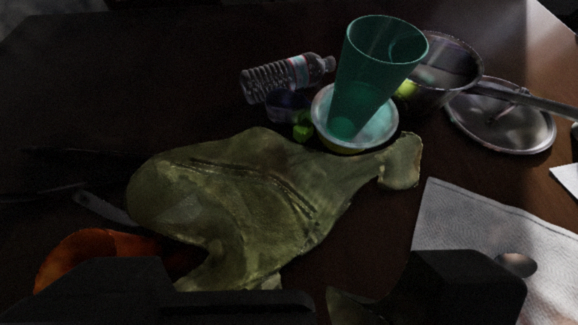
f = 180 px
what is distance of the utensil located at (90, 202) to the camera
Reply in plain English.
Answer: It's 288 mm away.
At what distance from the camera does the green block located at (305, 132) appear? Reply in plain English.
Answer: The depth is 307 mm.
In terms of depth, which comes first from the camera: the teal cup located at (387, 52) or the clear plastic bottle located at (254, 80)? Reply in plain English.
Answer: Closer: the teal cup
Check which of the surface at (92, 197) and the green cloth located at (219, 185) is farther from the camera. Reply in plain English.
Answer: That would be the surface at (92, 197).
Okay, the surface at (527, 78) versus the surface at (115, 1): which one's closer to the camera? Reply in plain English.
Answer: The surface at (527, 78) is in front.
is the surface at (410, 232) more distant from the lens than the surface at (545, 19)
Answer: no
